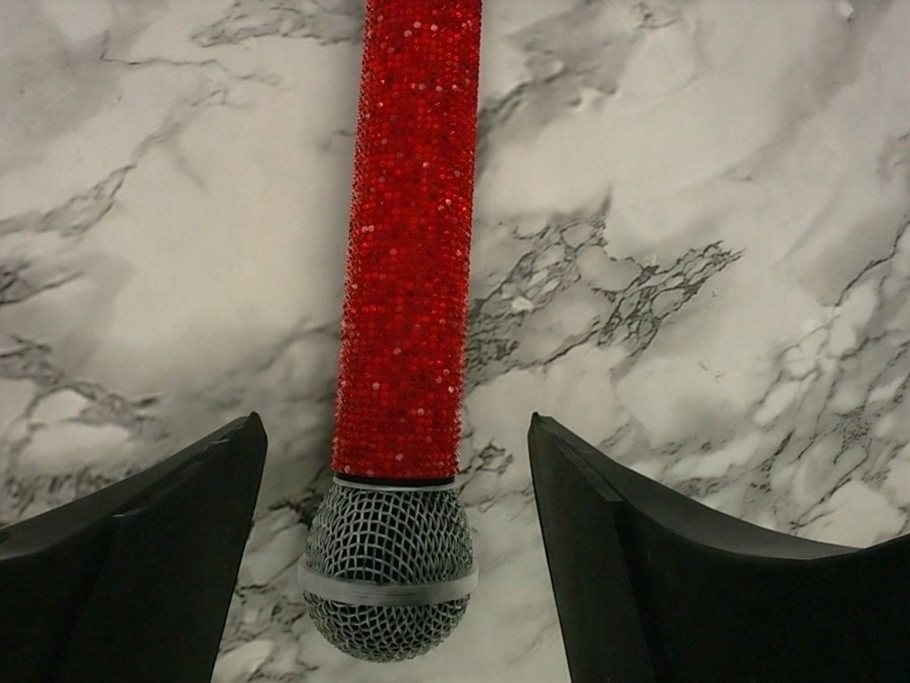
the surface at (3, 126) horizontal side vs hand ... Left.
tool tip to the red microphone at (411, 324) ... 3.5 cm.
the surface at (478, 7) horizontal offset from tool tip ... 2.9 cm to the right.
forward distance from fingertips along the gripper's pointing direction to the surface at (3, 126) ... 11.2 cm.
